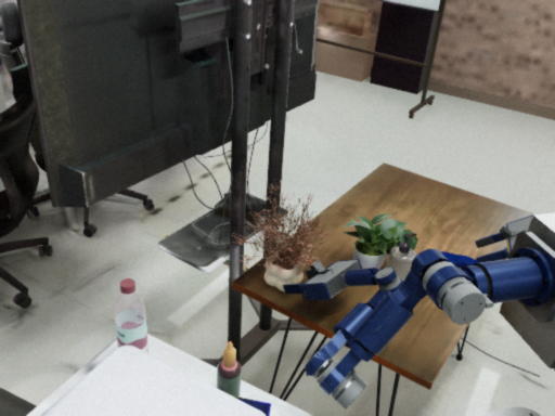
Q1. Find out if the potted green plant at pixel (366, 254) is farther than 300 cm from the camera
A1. No

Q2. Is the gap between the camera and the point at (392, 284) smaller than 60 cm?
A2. No

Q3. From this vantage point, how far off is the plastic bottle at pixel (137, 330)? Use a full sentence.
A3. The plastic bottle at pixel (137, 330) sits 126 cm from the camera.

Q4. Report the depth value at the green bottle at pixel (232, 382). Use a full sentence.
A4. In this image, the depth of the green bottle at pixel (232, 382) is roughly 120 cm.

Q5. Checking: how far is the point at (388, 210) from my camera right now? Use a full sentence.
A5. From the lens, the point at (388, 210) is about 204 cm away.

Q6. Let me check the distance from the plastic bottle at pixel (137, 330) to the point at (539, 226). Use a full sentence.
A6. A straight line from the plastic bottle at pixel (137, 330) to the point at (539, 226) would be 88 cm long.

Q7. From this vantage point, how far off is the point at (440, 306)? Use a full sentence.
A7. In camera coordinates, the point at (440, 306) has a depth of 107 cm.

